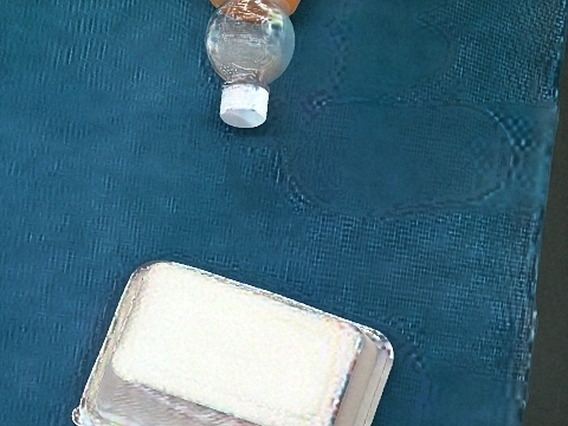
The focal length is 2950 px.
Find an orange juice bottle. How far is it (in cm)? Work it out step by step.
Position in the image: (253, 55)
Opposite edges: (204, 41), (294, 48)
Apparent size = sqrt((294 - 204)^2 + (48 - 41)^2) = 90 px
Real size: about 5.8 cm
Distance from the camera = focal length * real size / apparent size = 2950 * 5.8 / 90 = 190.1 cm
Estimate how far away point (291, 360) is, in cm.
179.0
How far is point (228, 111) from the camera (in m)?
1.879
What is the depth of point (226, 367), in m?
1.788
